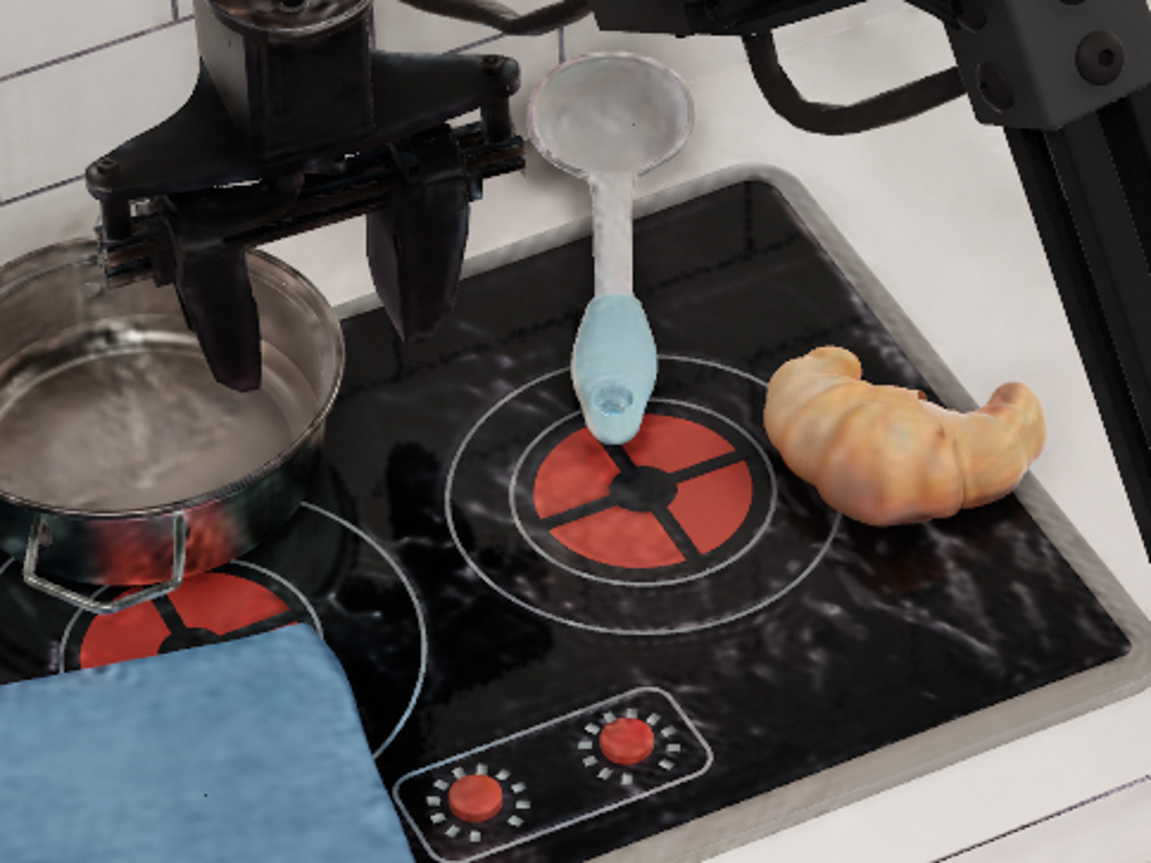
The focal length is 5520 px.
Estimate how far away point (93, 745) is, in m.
1.221
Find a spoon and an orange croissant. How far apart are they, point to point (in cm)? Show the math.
Spoon: at (636, 98), depth ≈ 137.2 cm
Orange croissant: at (916, 462), depth ≈ 124.8 cm
Gap in the image plane ≈ 10.0 cm
Depth gap = 137.2 - 124.8 = 12.4 cm
Distance = sqrt(gap in the image plane^2 + depth gap^2) = sqrt(10.0^2 + 12.4^2) = 15.9 cm
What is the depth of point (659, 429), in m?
1.292
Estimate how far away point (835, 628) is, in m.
1.240
